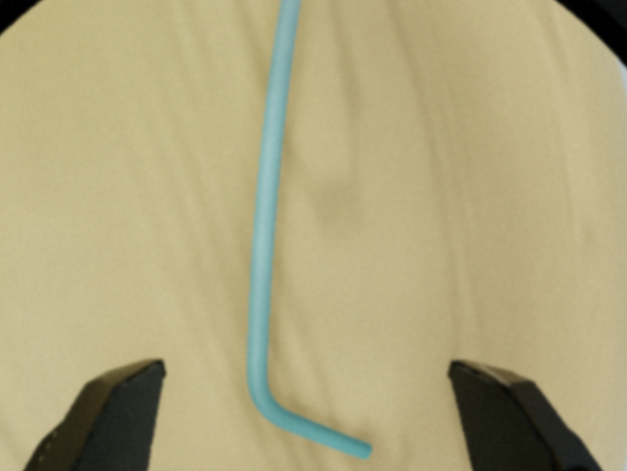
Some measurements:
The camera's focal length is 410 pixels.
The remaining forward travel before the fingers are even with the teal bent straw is 0.043 metres.
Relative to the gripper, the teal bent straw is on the left.
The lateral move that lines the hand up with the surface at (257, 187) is 0.016 metres to the left.
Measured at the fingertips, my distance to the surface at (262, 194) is 0.060 metres.
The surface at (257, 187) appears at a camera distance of 0.130 metres.
